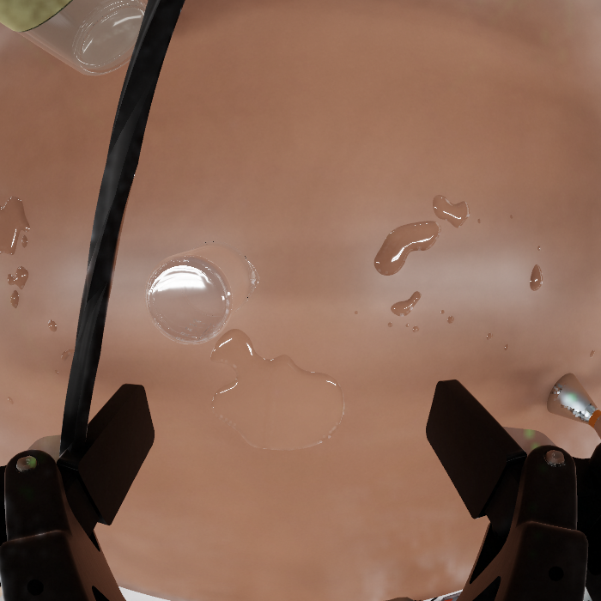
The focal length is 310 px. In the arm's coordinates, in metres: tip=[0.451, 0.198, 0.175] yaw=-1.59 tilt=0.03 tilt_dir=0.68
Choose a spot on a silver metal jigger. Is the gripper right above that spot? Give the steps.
Silver metal jigger: at (578, 401)
Spot straight below the gripper: (291, 310)
Offset right in the image ≈ 0.258 m
Offset up in the image ≈ -0.080 m
Image right, in the arm's axes = (cos(yaw), sin(yaw)) = (cos(-1.59), sin(-1.59)) = (-0.019, -1.000)
Image up, in the arm's axes = (-sin(yaw), cos(yaw)) = (1.000, -0.019)
Move = offset right · image right + offset up · image up = 0.258 · (-0.019, -1.000) + (-0.080) · (1.000, -0.019) = (-0.085, -0.256) m
Target = tip + move = (0.451, 0.198) + (-0.085, -0.256) = (0.366, -0.058) m
Length of the move = √((-0.085)² + (-0.256)²) = 0.270 m
Lined up (within 0.02 m)? 0.270 ≥ 0.02, so no
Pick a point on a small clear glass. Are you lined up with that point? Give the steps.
Small clear glass: at (181, 303)
Spot straight below the gripper: (291, 310)
Offset right in the image ≈ -0.049 m
Offset up in the image ≈ 0.019 m
Image right, in the arm's axes = (cos(yaw), sin(yaw)) = (cos(-1.59), sin(-1.59)) = (-0.019, -1.000)
Image up, in the arm's axes = (-sin(yaw), cos(yaw)) = (1.000, -0.019)
Move = offset right · image right + offset up · image up = -0.049 · (-0.019, -1.000) + 0.019 · (1.000, -0.019) = (0.020, 0.049) m
Target = tip + move = (0.451, 0.198) + (0.020, 0.049) = (0.471, 0.247) m
Length of the move = √(0.020² + 0.049²) = 0.053 m
Lined up (within 0.02 m)? 0.053 ≥ 0.02, so no
